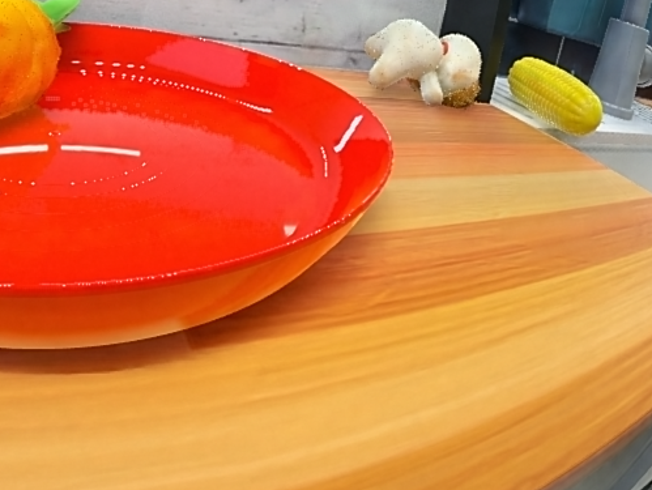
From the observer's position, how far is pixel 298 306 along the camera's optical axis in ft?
0.339

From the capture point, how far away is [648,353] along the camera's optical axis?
0.110m

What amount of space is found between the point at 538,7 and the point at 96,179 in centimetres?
36.8

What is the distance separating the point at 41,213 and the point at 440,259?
94 mm

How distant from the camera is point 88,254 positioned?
0.095 m

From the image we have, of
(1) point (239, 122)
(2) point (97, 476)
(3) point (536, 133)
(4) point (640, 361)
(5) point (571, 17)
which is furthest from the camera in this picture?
(5) point (571, 17)

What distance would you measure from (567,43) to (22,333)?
48.6 cm

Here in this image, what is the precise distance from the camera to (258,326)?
96mm

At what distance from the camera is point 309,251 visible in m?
0.088

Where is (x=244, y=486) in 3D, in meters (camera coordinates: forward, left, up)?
(0.067, 0.010, -0.033)

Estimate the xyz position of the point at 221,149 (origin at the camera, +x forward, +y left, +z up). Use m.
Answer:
(0.152, 0.031, 0.028)

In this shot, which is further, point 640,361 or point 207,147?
point 207,147

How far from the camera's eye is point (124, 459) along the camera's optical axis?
0.213 feet

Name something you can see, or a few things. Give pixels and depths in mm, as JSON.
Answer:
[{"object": "white toy", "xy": [427, 60], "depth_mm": 255}, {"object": "yellow corn toy", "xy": [582, 106], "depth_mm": 259}, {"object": "orange carrot toy", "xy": [1, 52], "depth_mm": 112}]

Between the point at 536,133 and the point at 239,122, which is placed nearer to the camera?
the point at 239,122

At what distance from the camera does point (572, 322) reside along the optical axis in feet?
0.383

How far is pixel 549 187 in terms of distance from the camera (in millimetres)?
195
